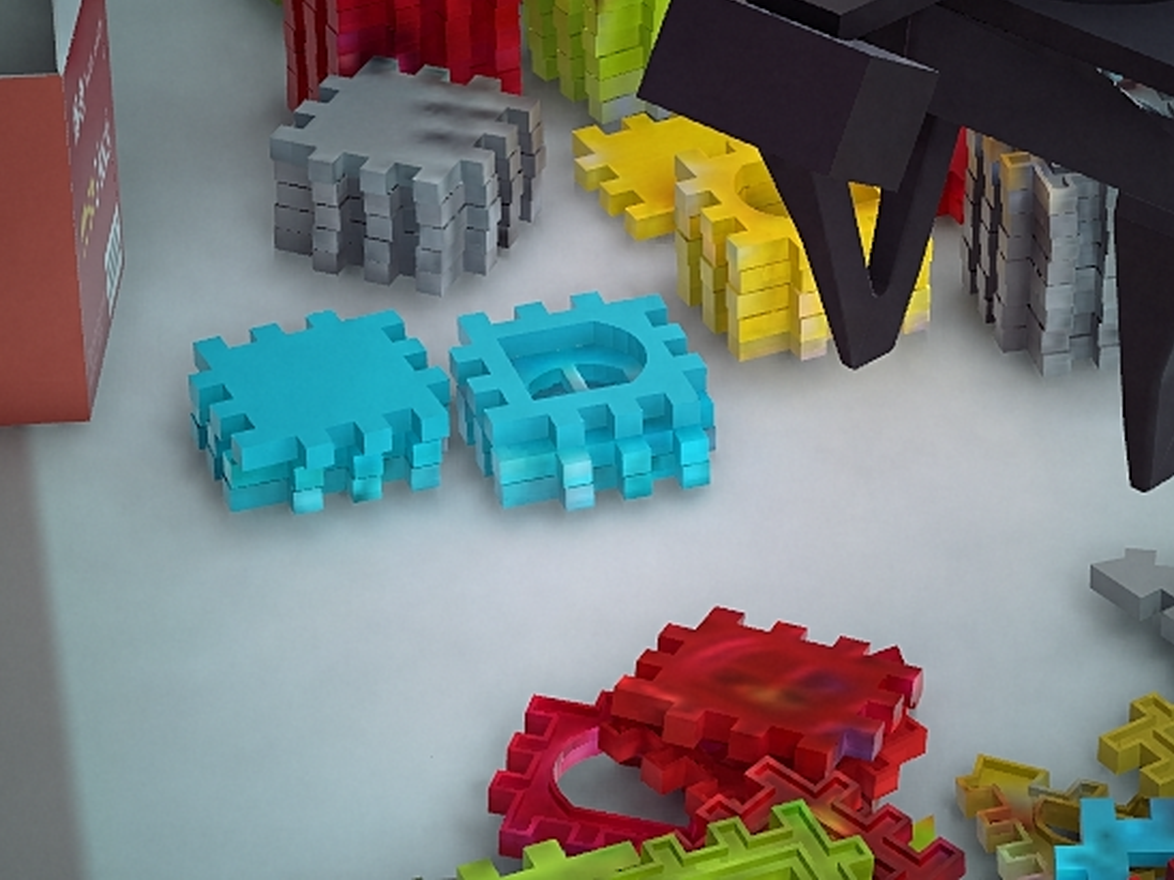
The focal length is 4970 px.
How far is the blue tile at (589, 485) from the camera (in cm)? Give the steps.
True size ≈ 4.7 cm
Edges: (499, 499), (711, 468)
Size in pixels = √((711 − 499)² + (499 − 468)²) = 214 px
Depth = focal length × true size ÷ size in pixels = 4970 × 4.7 ÷ 214 = 109.2 cm
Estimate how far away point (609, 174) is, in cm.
119.0
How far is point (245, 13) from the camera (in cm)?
126.8
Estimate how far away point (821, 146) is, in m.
0.842
